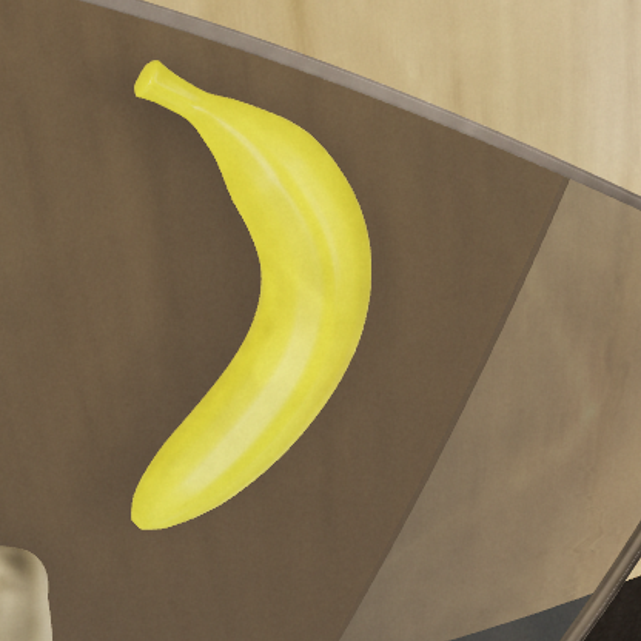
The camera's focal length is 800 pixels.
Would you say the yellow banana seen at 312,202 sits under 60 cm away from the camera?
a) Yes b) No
a) Yes
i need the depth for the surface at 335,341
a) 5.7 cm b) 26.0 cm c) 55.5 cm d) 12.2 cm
b) 26.0 cm
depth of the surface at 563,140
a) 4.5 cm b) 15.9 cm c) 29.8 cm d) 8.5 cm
c) 29.8 cm
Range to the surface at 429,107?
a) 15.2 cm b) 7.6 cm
a) 15.2 cm
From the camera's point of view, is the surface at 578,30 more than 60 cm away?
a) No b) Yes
a) No
